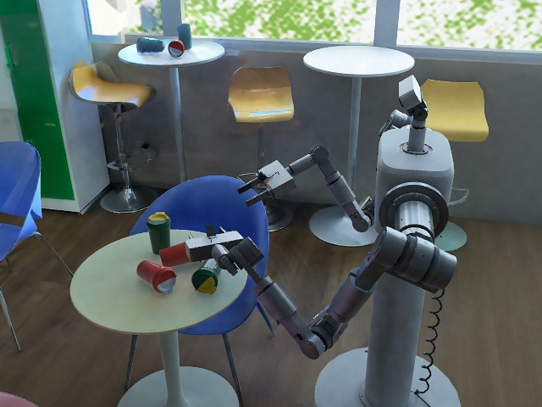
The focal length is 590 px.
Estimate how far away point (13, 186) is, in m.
2.890
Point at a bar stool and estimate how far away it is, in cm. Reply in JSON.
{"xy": [125, 102], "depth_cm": 347.3}
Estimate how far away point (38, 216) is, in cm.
284.6
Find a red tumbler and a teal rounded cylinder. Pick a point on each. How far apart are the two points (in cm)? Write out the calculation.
Red tumbler: pixel (148, 270), depth ~ 193.6 cm
Teal rounded cylinder: pixel (141, 47), depth ~ 324.1 cm
Gap in the image plane ~ 112.9 cm
Depth gap = 324.1 - 193.6 = 130.5 cm
Total distance = sqrt(gap in the image plane**2 + depth gap**2) = sqrt(112.9**2 + 130.5**2) = 172.6 cm
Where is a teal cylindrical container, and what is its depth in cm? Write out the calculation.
Position in the image: (184, 36)
Edges: (183, 22), (186, 49)
Size in pixels = sqrt((186 - 183)**2 + (49 - 22)**2) = 27 px
Actual size ~ 14.6 cm
Depth = focal length * actual size / size in pixels = 590 * 14.6 / 27 = 319.0 cm
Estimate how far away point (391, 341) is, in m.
1.858
